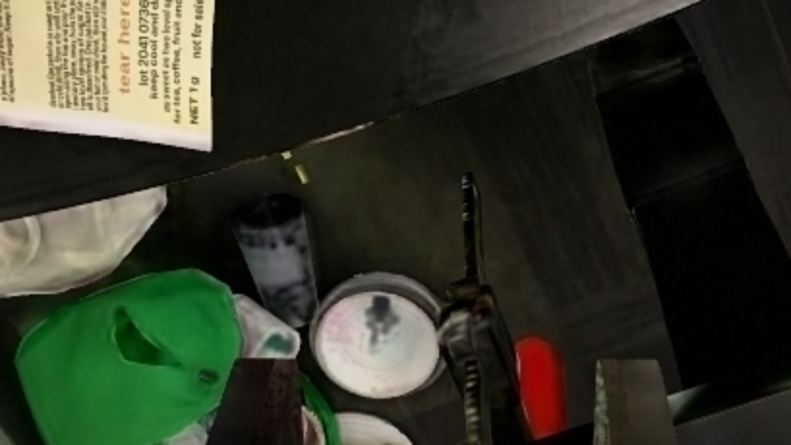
**Question:** What's the camera's distance to the black tumbler at x=287, y=244?
1: 0.83 m 2: 0.52 m 3: 0.32 m 4: 1.34 m
**Answer:** 4

**Question:** How far should the jaws open to grab the black tumbler at x=287, y=244?
1: 0.27 m 2: 0.14 m 3: 0.07 m 4: 0.53 m
**Answer:** 3

**Question:** Can you estimate how long the black tumbler at x=287, y=244 is?
1: 0.17 m 2: 0.36 m 3: 0.04 m 4: 0.08 m
**Answer:** 1

